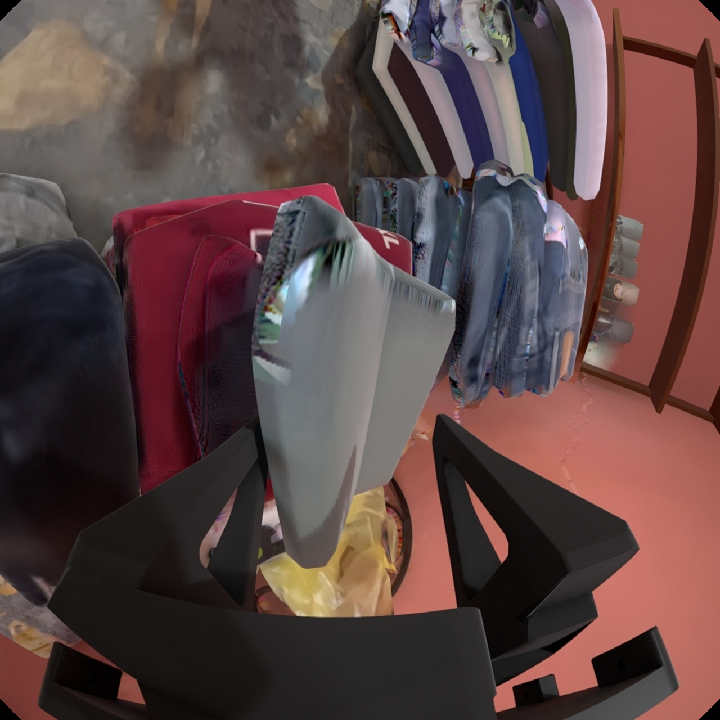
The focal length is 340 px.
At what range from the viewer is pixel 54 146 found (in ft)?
0.353

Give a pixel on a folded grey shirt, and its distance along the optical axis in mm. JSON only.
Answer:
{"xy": [358, 315], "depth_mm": 116}

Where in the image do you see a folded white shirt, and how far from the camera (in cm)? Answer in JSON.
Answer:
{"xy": [588, 133], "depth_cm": 18.5}

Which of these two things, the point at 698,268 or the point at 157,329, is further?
the point at 698,268

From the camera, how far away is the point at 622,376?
1175 millimetres

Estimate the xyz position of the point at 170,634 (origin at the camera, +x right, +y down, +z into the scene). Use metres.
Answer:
(-0.027, 0.039, 0.032)

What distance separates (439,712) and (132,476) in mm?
157

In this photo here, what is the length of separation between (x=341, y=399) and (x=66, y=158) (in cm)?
20.5

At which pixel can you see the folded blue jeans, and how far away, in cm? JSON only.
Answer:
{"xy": [570, 269], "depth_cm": 29.4}

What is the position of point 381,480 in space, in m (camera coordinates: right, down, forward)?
(0.016, 0.090, 0.243)

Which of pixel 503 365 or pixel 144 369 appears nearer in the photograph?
pixel 144 369

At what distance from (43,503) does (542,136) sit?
0.446 metres

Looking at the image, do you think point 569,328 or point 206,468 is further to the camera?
point 569,328

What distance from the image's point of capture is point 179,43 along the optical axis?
0.132m

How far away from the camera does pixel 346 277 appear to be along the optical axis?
87 mm

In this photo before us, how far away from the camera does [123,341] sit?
0.409ft

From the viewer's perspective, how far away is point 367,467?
0.215 meters

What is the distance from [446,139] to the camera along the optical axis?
33.8 cm

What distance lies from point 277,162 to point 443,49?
0.567 feet

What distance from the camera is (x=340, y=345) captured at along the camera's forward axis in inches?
3.90
